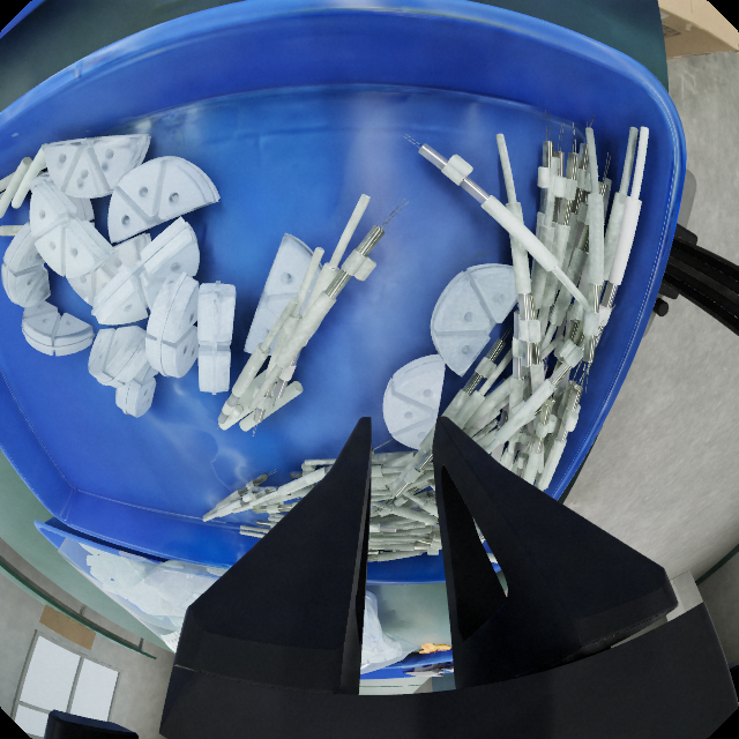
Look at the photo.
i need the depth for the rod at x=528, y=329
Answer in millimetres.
about 93 millimetres

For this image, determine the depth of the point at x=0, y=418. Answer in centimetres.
about 12.6 centimetres

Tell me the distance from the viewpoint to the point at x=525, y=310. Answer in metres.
about 0.092 metres

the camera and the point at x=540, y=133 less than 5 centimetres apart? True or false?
false

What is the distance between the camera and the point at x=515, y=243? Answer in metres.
about 0.086 metres

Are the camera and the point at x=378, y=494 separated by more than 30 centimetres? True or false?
false

